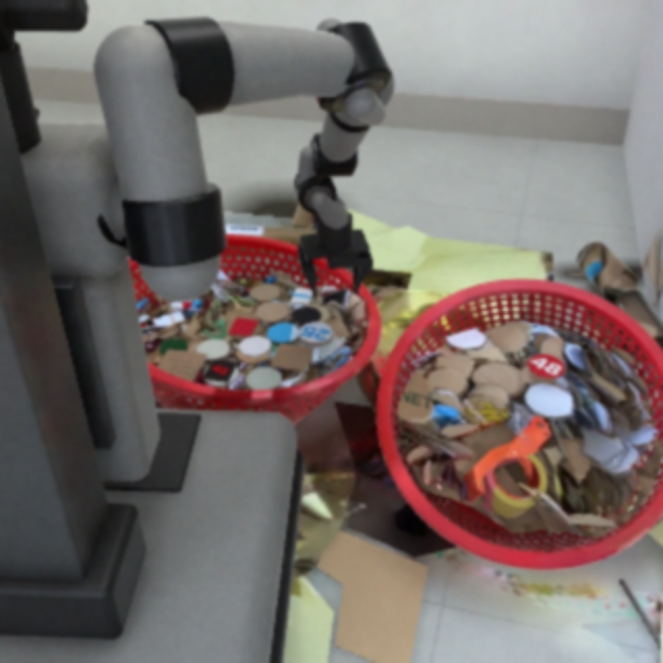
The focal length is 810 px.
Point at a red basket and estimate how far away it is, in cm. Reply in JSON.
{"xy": [653, 512], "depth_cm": 110.6}
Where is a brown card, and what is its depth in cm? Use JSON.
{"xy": [392, 587], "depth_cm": 116.7}
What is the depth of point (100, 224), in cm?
77.0
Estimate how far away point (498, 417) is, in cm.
119.6
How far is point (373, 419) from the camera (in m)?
1.46
